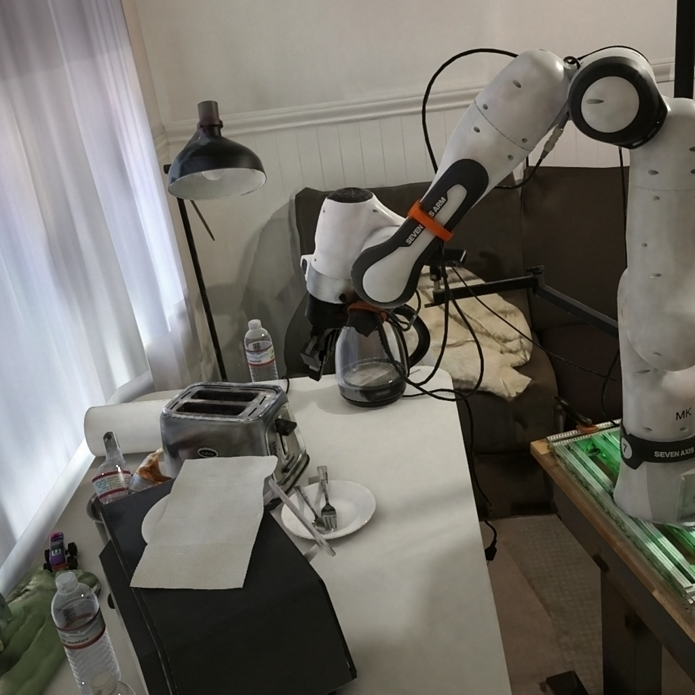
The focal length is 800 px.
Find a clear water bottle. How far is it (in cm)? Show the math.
Location: (261, 363)
Endpoints: (247, 360), (274, 355)
Size in pixels = √((274 − 247)² + (360 − 355)²) = 27 px
Actual size ≈ 6.2 cm
Depth = focal length × actual size / size in pixels = 800 × 6.2 / 27 = 183.7 cm
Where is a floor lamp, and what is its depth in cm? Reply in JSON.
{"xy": [199, 165], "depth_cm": 152.7}
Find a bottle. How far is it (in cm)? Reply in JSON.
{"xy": [77, 615], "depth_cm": 106.9}
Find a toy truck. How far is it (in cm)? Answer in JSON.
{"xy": [58, 539], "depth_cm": 142.9}
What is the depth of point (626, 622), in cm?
137.9
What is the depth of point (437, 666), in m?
1.108
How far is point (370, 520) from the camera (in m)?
1.423
